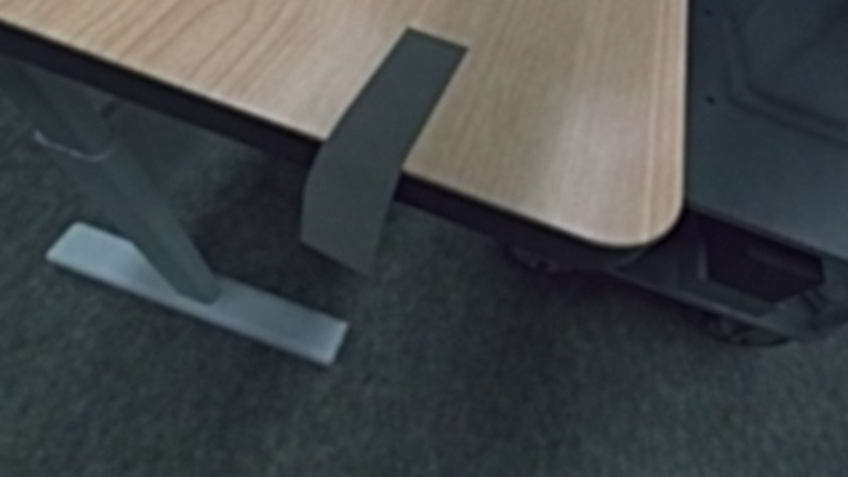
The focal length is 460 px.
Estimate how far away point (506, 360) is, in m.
0.752
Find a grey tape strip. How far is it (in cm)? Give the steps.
Pixel: (331, 209)
Endpoints: (335, 126), (407, 157)
Apparent span = sqrt((407 - 335)**2 + (157 - 126)**2) = 78 px
True span ~ 2.0 cm
Distance = focal length * true span / apparent span = 460 * 2.0 / 78 = 11.8 cm
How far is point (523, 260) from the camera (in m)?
0.816
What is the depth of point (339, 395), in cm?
67.7
